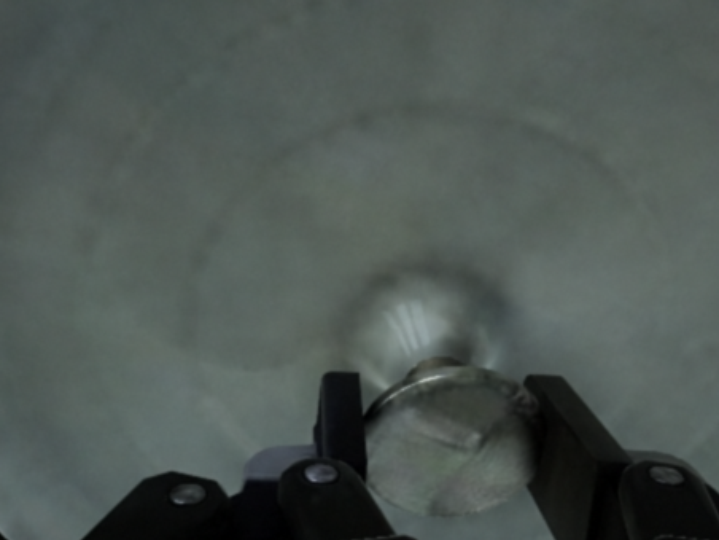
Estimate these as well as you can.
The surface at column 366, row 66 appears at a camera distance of 157 millimeters.
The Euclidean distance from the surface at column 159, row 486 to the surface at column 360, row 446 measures 34 millimeters.
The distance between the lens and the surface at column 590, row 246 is 180 millimeters.
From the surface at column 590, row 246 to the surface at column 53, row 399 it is 121 millimeters.
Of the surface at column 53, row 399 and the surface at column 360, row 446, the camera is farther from the surface at column 53, row 399.
